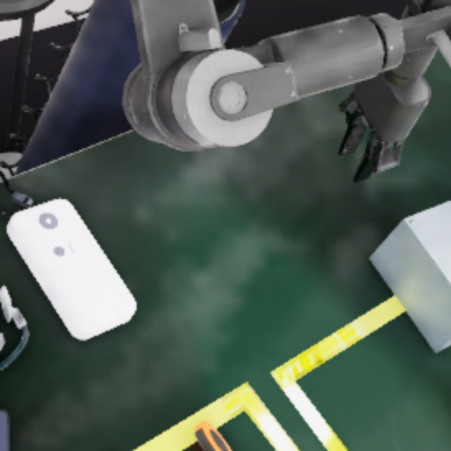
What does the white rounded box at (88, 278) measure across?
0.07 metres

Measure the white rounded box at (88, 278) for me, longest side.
0.15 metres

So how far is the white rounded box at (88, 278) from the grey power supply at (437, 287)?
0.41 metres

